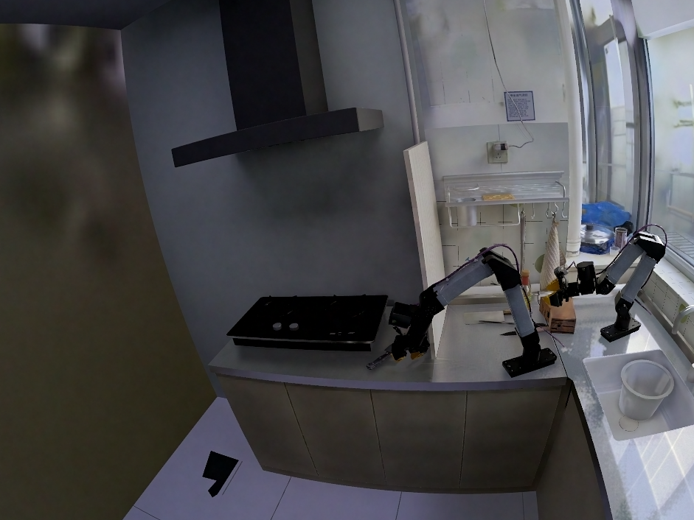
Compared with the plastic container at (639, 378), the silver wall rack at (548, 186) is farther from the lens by 1.0 ft.
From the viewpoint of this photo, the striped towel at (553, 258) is 4.3 ft away.
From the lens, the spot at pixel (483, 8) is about 3.5 ft away.
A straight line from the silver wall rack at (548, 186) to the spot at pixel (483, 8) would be 2.5 ft long.
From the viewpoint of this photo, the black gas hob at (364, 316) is 4.9 ft away.
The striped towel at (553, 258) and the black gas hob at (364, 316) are 2.8 ft apart.
